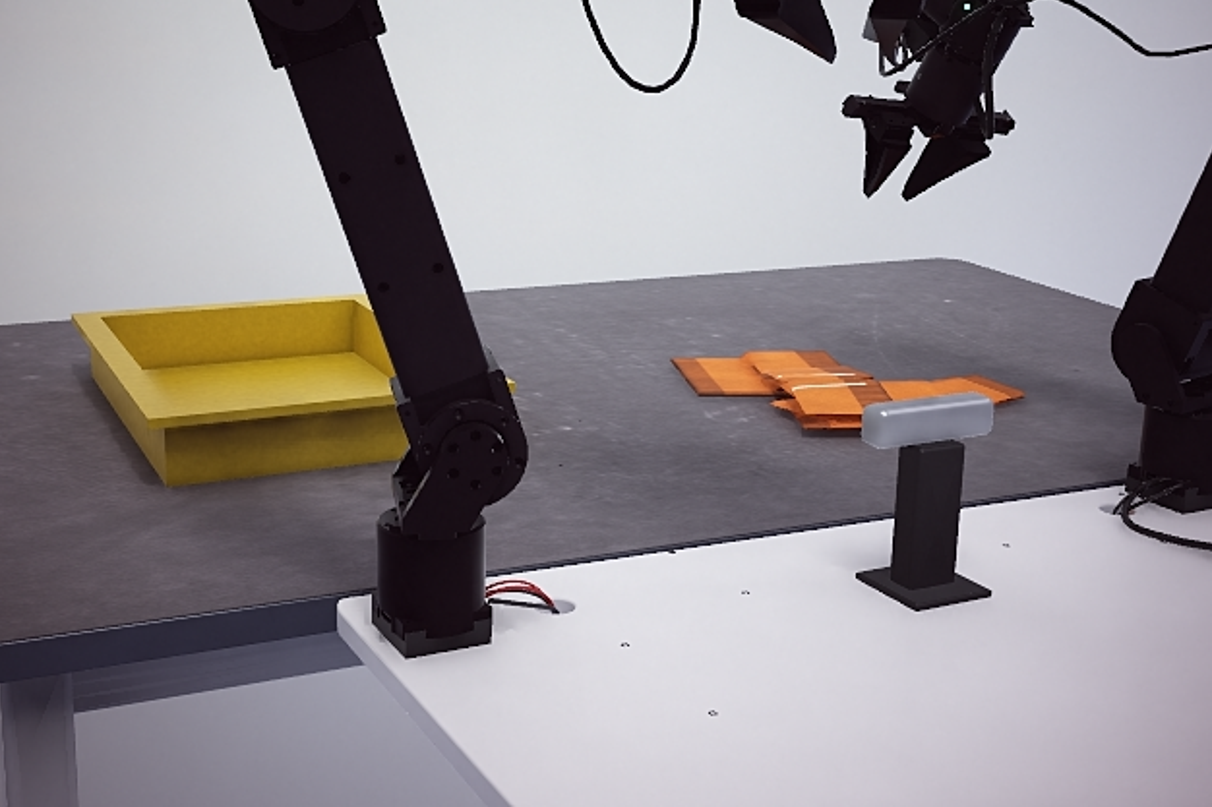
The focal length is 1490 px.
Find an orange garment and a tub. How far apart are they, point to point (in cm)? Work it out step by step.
Orange garment: at (814, 395), depth ≈ 128.1 cm
Tub: at (177, 360), depth ≈ 139.0 cm
Offset across the image ≈ 57.4 cm
Depth offset = 139.0 - 128.1 = 10.9 cm
Distance = √(offset across the image² + depth offset²) = √(57.4² + 10.9²) = 58.4 cm
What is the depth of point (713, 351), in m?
1.527
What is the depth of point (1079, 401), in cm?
137.6
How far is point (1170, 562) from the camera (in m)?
0.986
